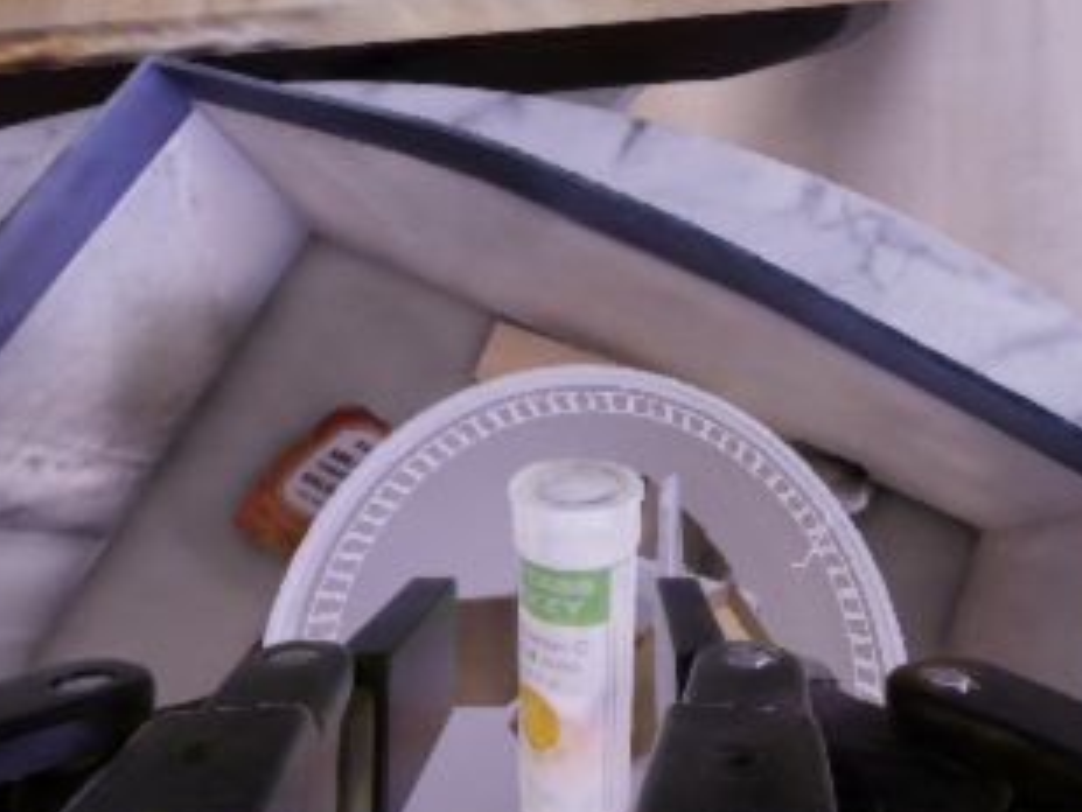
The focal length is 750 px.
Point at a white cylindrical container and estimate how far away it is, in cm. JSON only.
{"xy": [576, 628], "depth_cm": 17.3}
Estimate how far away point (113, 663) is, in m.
0.078
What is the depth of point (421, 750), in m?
0.101
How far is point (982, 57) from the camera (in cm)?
122.3
